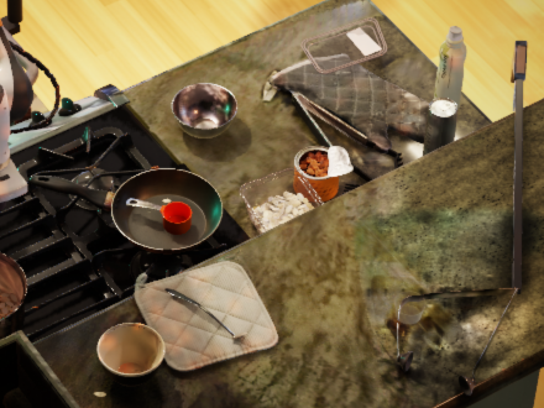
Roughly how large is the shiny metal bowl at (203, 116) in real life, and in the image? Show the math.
Actual size: about 12.3 cm
Edge pixels: (172, 110), (237, 110)
Size in pixels = 237 - 172 = 65 px
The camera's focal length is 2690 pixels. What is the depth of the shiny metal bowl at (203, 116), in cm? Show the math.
Distance = focal length * actual size / size in pixels = 2690 * 12.3 / 65 = 509.0 cm
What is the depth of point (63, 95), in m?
6.465
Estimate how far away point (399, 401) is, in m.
4.462
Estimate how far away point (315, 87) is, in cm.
518.8
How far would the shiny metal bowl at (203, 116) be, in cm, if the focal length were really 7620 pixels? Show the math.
Distance = focal length * actual size / size in pixels = 7620 * 12.3 / 65 = 1441.9 cm
